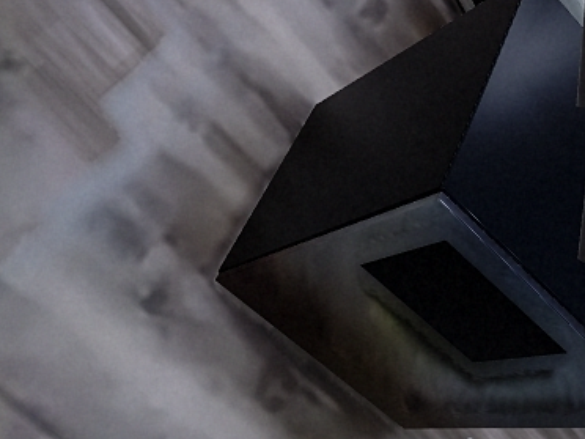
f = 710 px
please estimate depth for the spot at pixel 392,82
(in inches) 38.8 in
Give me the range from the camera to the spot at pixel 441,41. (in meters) 0.940 m
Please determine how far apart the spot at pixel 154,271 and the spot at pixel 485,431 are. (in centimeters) 68.6 cm
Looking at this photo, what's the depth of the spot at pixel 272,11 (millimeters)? 1235 mm
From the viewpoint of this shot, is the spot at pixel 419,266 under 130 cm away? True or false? true
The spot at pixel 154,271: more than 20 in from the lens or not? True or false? true
